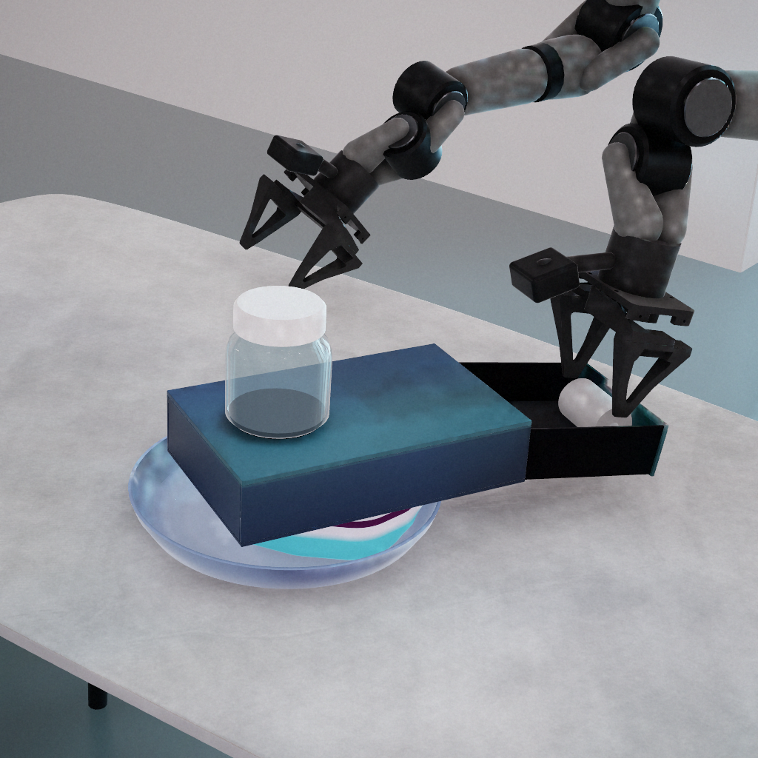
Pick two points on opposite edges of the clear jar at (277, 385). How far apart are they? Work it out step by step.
Real span ≈ 7.8 cm
Opposite edges: (225, 384), (330, 387)
Apparent span = √((330 - 225)² + (387 - 384)²) = 105 px
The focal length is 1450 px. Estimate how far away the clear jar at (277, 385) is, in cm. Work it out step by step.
Depth = focal length × real span / apparent span = 1450 × 7.8 / 105 = 107.7 cm
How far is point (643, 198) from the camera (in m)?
1.157
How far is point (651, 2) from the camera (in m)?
1.650
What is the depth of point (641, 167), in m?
1.154
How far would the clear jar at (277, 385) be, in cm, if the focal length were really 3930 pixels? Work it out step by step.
Depth = focal length × real span / apparent span = 3930 × 7.8 / 105 = 291.9 cm
